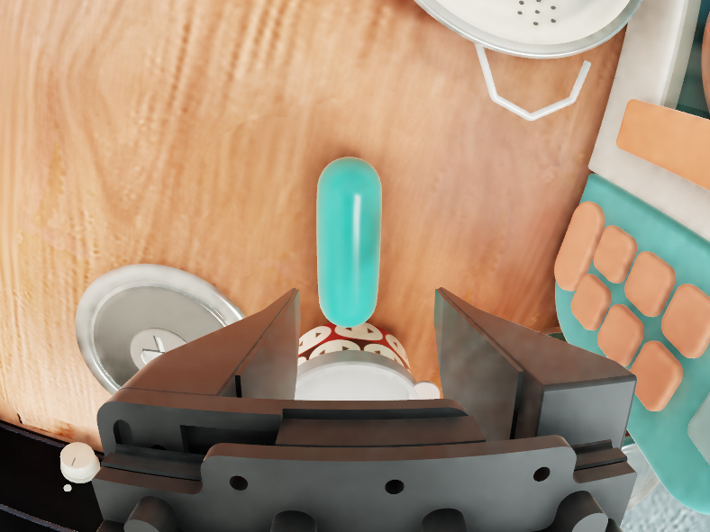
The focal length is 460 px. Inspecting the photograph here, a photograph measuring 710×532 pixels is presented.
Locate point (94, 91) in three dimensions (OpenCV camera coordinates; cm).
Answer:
(-10.9, -7.2, 16.2)

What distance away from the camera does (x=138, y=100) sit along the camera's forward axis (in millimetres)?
165

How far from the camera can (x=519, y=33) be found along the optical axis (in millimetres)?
131

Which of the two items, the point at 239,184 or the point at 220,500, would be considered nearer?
the point at 220,500

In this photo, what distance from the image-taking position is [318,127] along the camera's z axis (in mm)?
176

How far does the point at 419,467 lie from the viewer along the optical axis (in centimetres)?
5.4

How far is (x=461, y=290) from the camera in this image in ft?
0.70

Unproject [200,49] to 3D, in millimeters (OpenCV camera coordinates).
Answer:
(-60, -84, 159)

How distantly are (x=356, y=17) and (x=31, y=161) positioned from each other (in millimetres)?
158

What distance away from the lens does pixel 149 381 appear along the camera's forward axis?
0.07 m

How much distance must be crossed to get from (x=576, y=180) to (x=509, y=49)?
0.09 meters

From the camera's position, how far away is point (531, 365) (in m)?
0.08

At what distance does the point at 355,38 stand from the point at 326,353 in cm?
12.8

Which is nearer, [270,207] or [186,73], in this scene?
[186,73]

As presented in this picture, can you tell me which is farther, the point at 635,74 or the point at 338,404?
the point at 635,74

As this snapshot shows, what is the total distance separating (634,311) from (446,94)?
111mm

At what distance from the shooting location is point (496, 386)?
0.09 meters
